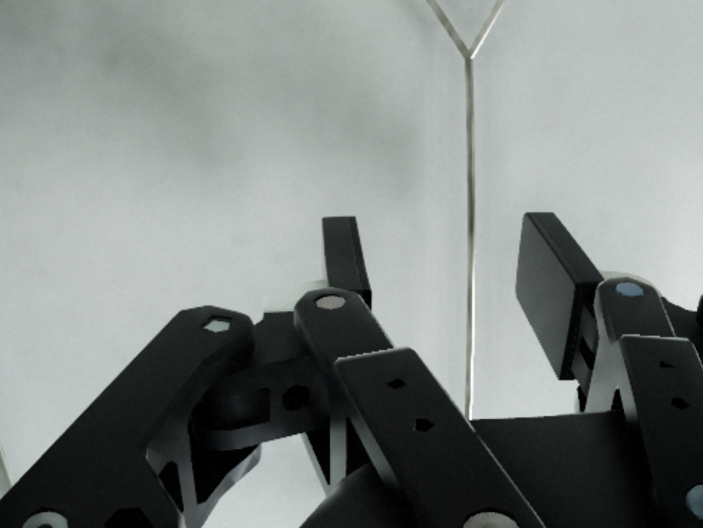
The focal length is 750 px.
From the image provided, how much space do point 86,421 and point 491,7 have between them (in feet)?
0.454

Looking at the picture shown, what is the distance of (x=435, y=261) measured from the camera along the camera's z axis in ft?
0.654

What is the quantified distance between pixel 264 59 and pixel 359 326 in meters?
0.090

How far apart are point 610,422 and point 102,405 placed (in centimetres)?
6.8

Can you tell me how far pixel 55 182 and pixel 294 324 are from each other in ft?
0.318

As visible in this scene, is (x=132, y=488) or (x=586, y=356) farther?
(x=586, y=356)

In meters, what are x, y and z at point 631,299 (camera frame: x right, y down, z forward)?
(0.048, 0.006, 0.123)

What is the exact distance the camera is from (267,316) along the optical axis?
129 mm

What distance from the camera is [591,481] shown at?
8.6 cm

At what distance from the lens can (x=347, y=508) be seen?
0.275 feet

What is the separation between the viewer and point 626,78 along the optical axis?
0.186m

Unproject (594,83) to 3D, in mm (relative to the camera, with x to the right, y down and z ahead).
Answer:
(64, -46, 186)

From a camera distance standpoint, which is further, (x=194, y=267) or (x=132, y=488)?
(x=194, y=267)

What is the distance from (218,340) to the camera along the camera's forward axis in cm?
11.2

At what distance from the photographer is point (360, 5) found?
17.6cm

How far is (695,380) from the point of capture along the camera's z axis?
3.72 inches
